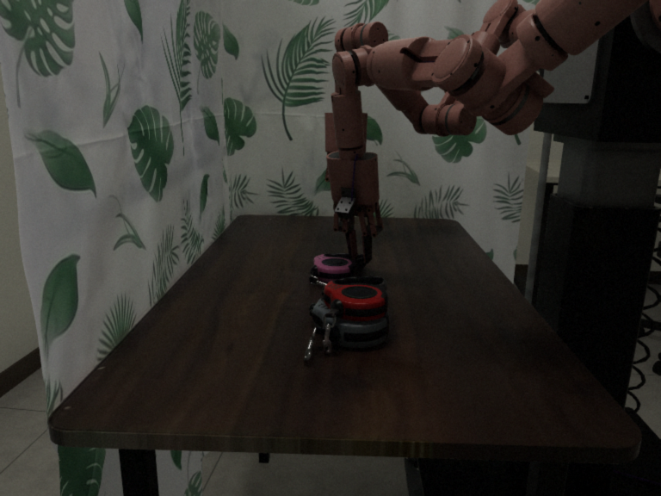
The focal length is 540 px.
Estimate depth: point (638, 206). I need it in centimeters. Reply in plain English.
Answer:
Point (638, 206) is at a depth of 88.2cm.
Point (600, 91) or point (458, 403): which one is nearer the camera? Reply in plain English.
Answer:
The nearer to the camera, of point (600, 91) and point (458, 403), is point (458, 403).
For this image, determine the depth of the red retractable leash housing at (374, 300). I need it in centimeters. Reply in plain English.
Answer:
The distance from the camera to the red retractable leash housing at (374, 300) is 69.5cm.
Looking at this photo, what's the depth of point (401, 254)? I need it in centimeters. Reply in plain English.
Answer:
The estimated depth of point (401, 254) from the camera is 112.9cm.
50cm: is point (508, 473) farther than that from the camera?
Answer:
Yes.
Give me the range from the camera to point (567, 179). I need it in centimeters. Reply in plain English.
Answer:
The z-distance from the camera to point (567, 179) is 94.5cm.
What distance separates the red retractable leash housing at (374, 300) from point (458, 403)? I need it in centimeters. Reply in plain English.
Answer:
Measured point to point, the red retractable leash housing at (374, 300) and point (458, 403) are 17.3cm apart.
